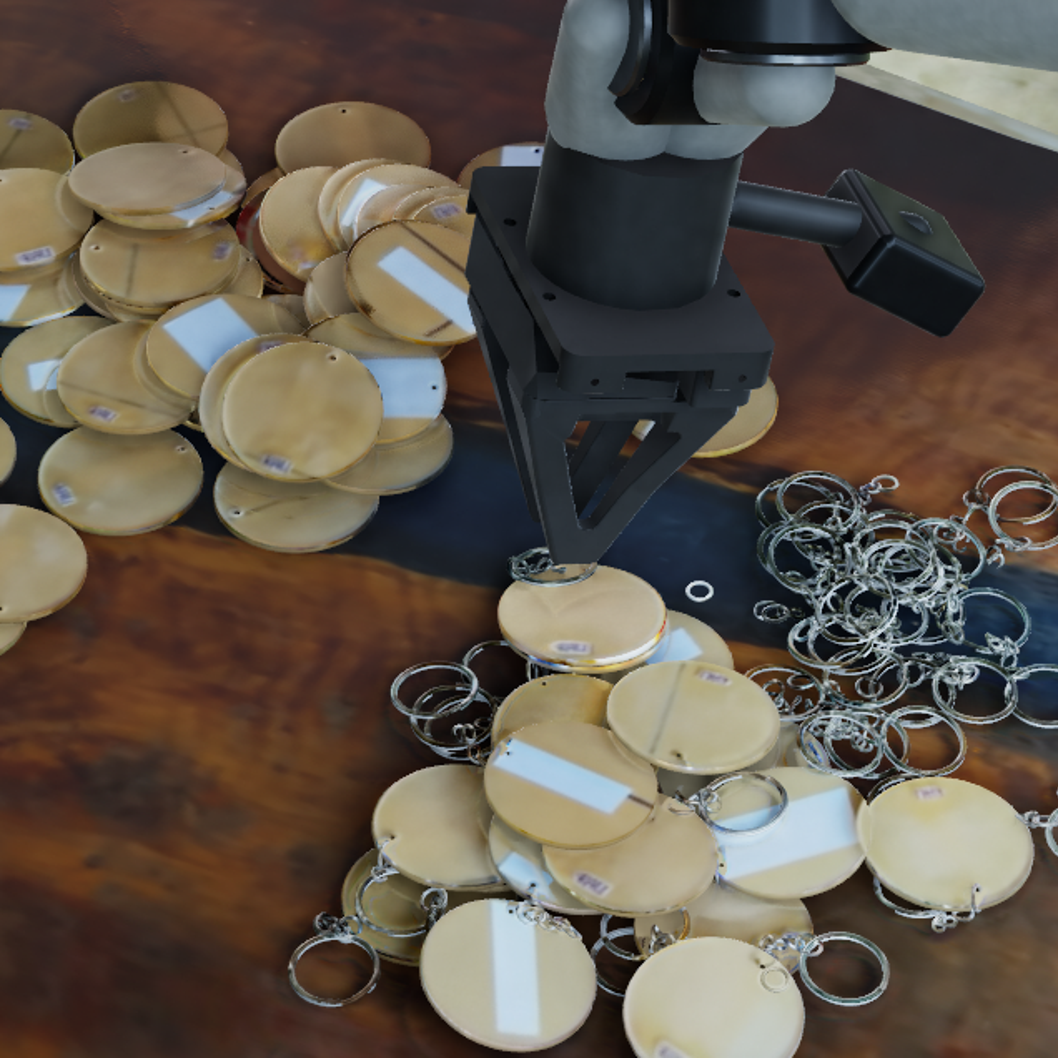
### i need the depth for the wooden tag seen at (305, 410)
1.77 meters.

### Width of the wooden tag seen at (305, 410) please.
0.05 meters.

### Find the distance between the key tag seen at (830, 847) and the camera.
1.65 meters.

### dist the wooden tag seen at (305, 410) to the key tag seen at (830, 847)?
0.24 meters.

